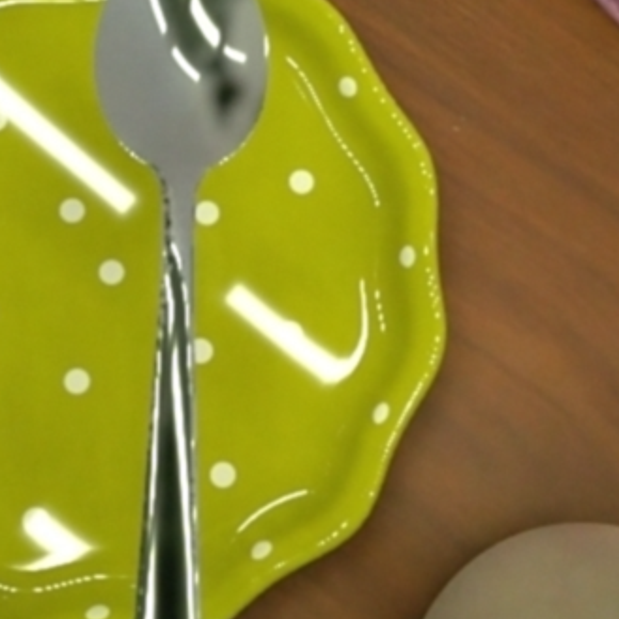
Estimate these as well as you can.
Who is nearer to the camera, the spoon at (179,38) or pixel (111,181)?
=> Going with the spoon at (179,38).
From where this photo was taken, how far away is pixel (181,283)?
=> That's 4.3 in.
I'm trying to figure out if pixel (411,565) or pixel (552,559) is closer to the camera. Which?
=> Pixel (552,559), by the look of it.
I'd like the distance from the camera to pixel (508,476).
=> 8.6 in from the camera.
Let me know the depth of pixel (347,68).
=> It's about 8.3 in away.
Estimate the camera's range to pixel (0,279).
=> Looks like 7.7 in.
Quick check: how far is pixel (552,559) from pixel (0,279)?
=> Estimated: 6.2 in.
